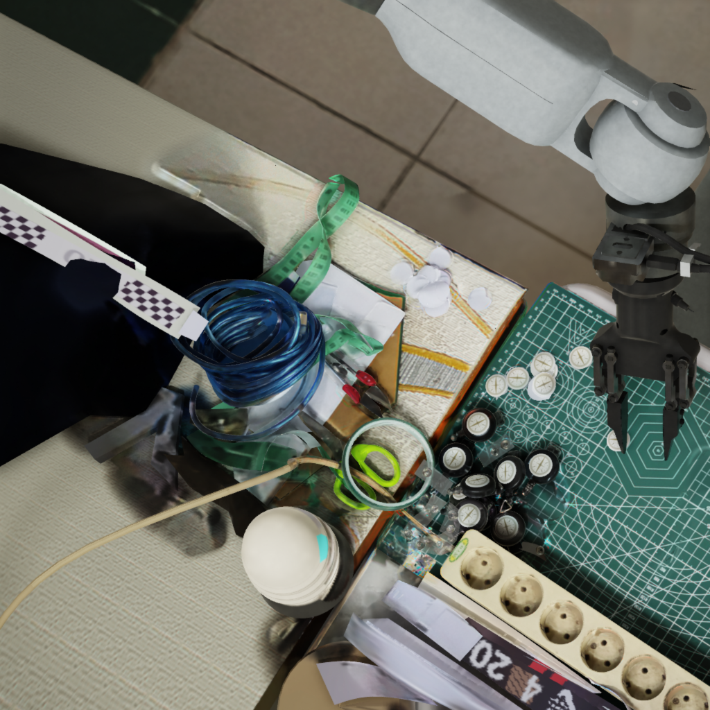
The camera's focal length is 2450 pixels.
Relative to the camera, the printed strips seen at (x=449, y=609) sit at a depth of 7.3 feet.
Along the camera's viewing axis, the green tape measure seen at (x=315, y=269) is 7.7 feet out.
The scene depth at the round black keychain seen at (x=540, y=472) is 7.4 feet.
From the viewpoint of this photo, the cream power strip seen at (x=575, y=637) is 7.2 feet away.
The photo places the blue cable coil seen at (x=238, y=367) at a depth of 7.5 feet.
